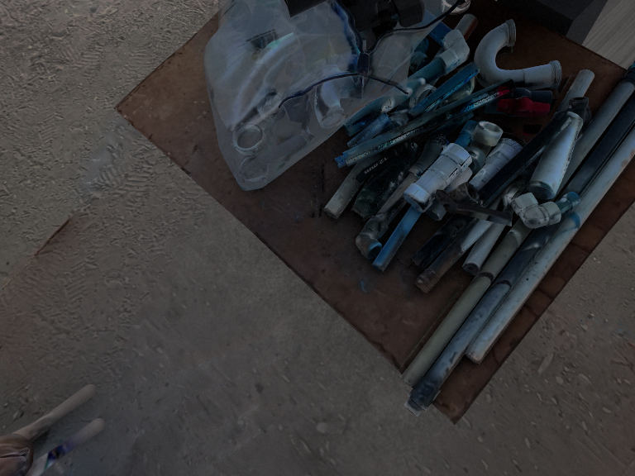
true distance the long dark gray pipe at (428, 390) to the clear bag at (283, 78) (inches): 17.4
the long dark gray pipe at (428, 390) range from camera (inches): 21.2
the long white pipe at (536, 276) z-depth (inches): 22.3
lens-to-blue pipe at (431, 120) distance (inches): 24.4
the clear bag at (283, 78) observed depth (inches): 21.8
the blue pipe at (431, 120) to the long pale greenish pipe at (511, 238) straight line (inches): 8.0
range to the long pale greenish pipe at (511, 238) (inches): 23.0
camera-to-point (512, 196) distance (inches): 22.9
